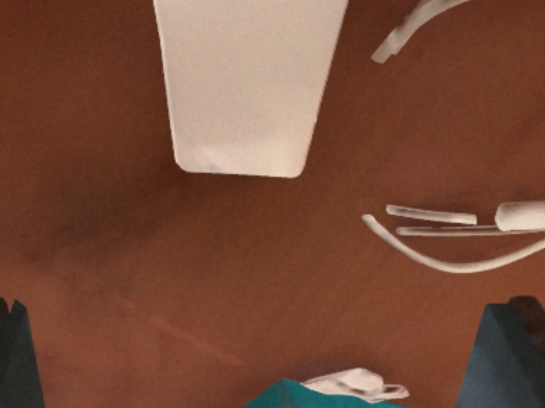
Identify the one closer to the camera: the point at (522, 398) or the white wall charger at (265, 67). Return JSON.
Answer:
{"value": "point at (522, 398)"}
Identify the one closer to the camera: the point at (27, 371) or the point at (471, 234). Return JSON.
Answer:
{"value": "point at (27, 371)"}
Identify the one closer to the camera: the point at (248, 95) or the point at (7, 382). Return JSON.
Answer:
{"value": "point at (7, 382)"}
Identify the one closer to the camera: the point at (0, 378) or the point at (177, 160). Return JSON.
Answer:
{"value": "point at (0, 378)"}
